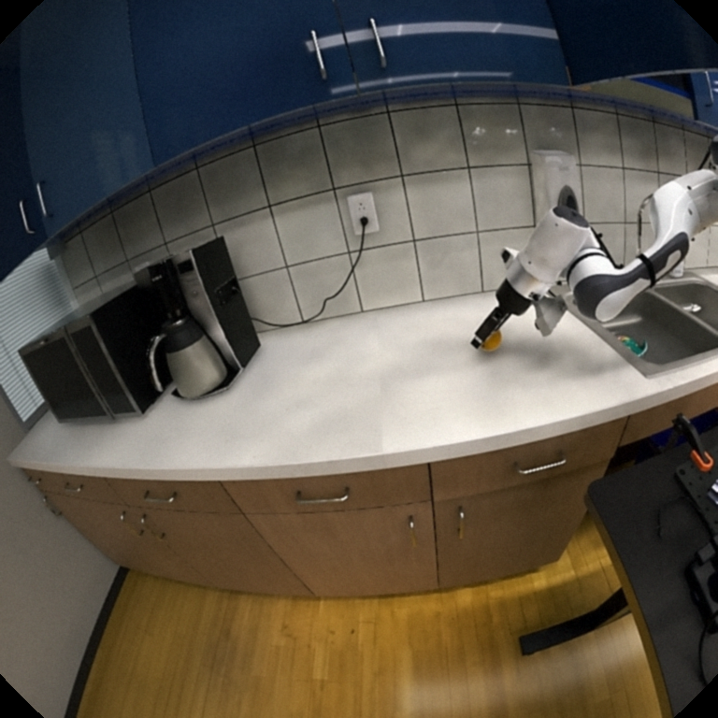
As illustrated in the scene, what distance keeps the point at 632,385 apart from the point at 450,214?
685 millimetres

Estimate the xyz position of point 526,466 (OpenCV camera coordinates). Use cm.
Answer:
(33.4, 21.5, 57.2)

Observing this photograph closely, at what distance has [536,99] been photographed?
678mm

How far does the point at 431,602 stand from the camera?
3.064ft

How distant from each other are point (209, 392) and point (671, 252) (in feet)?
3.412

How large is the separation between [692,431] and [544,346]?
1.308 ft

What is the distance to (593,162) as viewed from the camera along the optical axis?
2.469ft

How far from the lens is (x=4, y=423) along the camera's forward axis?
73.0 centimetres

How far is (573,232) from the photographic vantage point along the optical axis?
427 millimetres

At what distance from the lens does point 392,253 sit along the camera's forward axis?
96.4cm

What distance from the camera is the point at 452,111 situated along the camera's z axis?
0.733m

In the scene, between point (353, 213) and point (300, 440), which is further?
point (353, 213)

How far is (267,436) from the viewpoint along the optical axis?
0.614 meters

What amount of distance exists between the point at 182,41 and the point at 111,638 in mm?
2124

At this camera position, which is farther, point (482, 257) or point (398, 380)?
point (482, 257)

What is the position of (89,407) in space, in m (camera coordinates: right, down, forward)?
(-0.801, 0.143, 0.741)

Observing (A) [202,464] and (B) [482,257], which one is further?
(B) [482,257]
